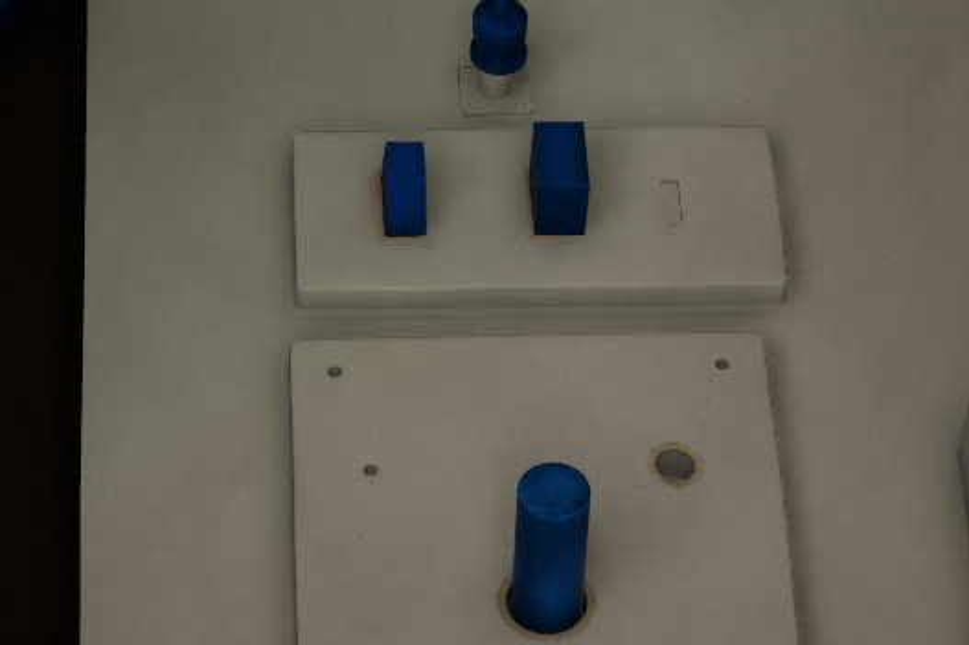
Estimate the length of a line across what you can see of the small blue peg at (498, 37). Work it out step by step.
Actual span ≈ 1.3 cm
Opposite edges: (473, 37), (525, 37)
Span in the image = 525 - 473 = 52 px
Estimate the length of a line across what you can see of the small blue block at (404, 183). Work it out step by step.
Actual span ≈ 2.3 cm
Opposite edges: (404, 141), (404, 237)
Span in the image = 237 - 141 = 96 px
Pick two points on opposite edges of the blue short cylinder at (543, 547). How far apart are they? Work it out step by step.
Actual span ≈ 1.5 cm
Opposite edges: (515, 546), (586, 550)
Span in the image = √((586 - 515)² + (550 - 546)²) = 71 px
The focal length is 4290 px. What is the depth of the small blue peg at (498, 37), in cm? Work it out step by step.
Depth = focal length × actual span / span in the image = 4290 × 1.3 / 52 = 107.2 cm
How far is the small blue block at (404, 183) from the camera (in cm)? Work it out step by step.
Depth = focal length × actual span / span in the image = 4290 × 2.3 / 96 = 102.8 cm
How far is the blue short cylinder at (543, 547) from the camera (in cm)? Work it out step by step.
Depth = focal length × actual span / span in the image = 4290 × 1.5 / 71 = 90.6 cm
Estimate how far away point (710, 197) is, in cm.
103.2
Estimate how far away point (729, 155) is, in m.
1.042
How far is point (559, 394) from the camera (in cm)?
99.1
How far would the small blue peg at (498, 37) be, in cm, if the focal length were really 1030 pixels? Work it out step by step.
Depth = focal length × actual span / span in the image = 1030 × 1.3 / 52 = 25.8 cm
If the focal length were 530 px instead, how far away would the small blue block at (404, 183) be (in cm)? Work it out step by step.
Depth = focal length × actual span / span in the image = 530 × 2.3 / 96 = 12.7 cm
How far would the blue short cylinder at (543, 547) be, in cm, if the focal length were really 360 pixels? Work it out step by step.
Depth = focal length × actual span / span in the image = 360 × 1.5 / 71 = 7.6 cm
